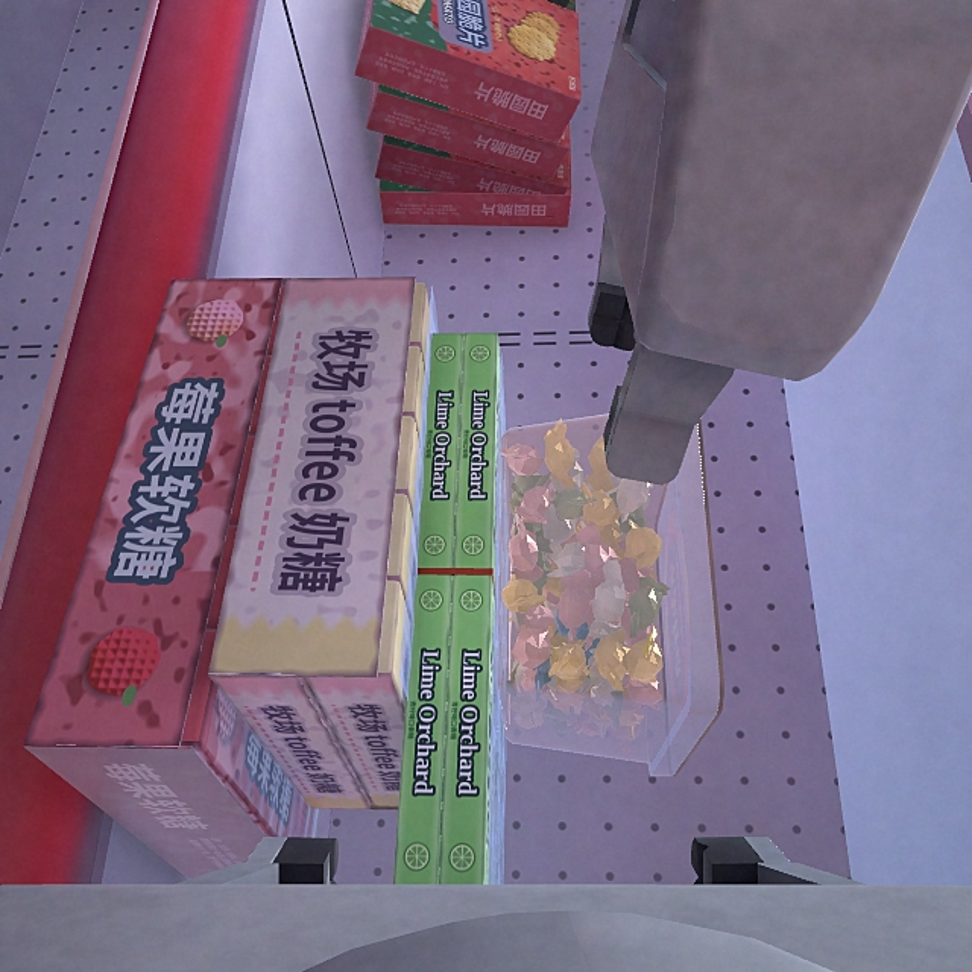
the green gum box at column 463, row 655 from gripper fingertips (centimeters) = 5.6
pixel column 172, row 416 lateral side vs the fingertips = left
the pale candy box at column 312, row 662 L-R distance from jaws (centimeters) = left 4.5
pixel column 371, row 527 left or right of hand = left
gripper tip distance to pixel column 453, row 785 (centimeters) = 3.2
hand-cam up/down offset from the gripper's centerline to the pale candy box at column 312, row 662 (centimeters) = up 3.8
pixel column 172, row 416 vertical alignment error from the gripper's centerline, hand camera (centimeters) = up 9.8
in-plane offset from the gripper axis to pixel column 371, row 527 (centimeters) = left 3.4, up 6.8
